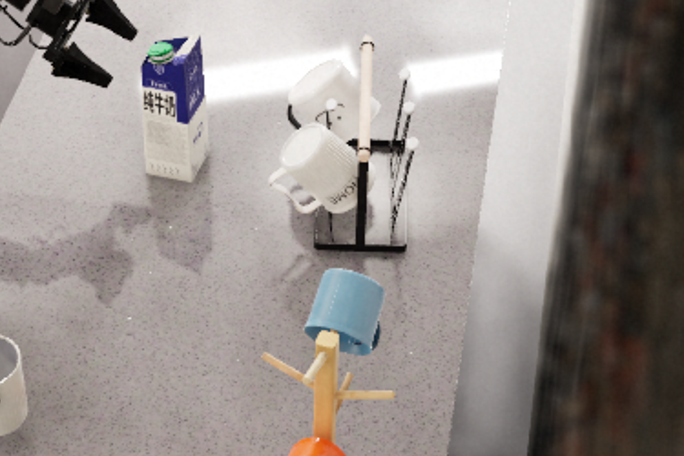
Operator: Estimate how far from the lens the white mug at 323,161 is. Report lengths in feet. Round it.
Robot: Estimated at 6 feet.
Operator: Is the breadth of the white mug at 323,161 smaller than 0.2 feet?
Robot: No.
